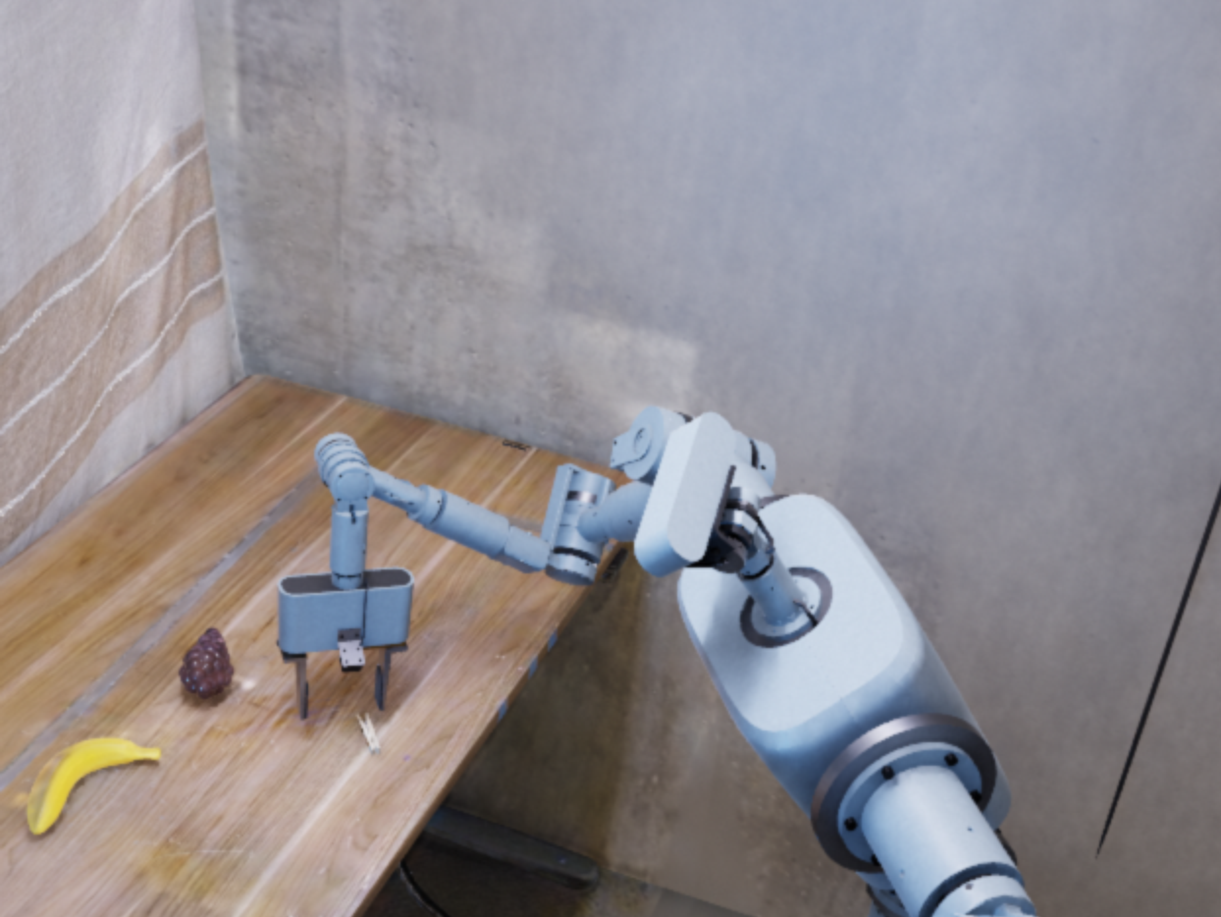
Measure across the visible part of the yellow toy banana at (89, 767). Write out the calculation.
Actual size: about 14.4 cm
Edge pixels: (27, 806), (131, 741)
Size in the image = sqrt((131 - 27)^2 + (806 - 741)^2) = 123 px
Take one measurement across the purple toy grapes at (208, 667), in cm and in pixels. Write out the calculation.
Actual size: about 7.9 cm
Edge pixels: (187, 692), (227, 646)
Size in the image = sqrt((227 - 187)^2 + (692 - 646)^2) = 61 px
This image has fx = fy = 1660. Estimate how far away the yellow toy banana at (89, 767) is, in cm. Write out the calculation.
Distance from the camera = focal length * actual size / size in the image = 1660 * 14.4 / 123 = 194.3 cm
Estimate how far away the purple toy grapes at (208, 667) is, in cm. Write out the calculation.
Distance from the camera = focal length * actual size / size in the image = 1660 * 7.9 / 61 = 215.0 cm
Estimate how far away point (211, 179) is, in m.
2.591
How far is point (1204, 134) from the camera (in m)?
2.179
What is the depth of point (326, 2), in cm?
247.3
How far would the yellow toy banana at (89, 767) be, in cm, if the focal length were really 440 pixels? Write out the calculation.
Distance from the camera = focal length * actual size / size in the image = 440 * 14.4 / 123 = 51.5 cm
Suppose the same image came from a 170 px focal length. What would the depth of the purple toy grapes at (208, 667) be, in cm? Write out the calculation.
Distance from the camera = focal length * actual size / size in the image = 170 * 7.9 / 61 = 22.0 cm
